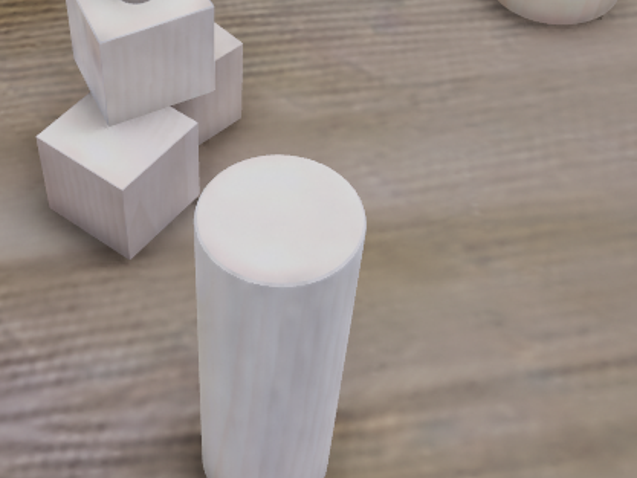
Width of the wooden block at (103,188) please. (Unit: centimeters) Roughly is fine. Digits only. 4
distance from camera to the tall wooden cylinder at (277,426)? (Unit: centimeters) Roughly is fine. Digits only. 22
What distance separates the light wooden ring from the camera? (Unit: centimeters) Roughly is fine. Digits only. 34
In the actual world, the wooden block at (103,188) is how far from the cube at (167,61)? (Unit: centimeters) Roughly is fine. Digits only. 4
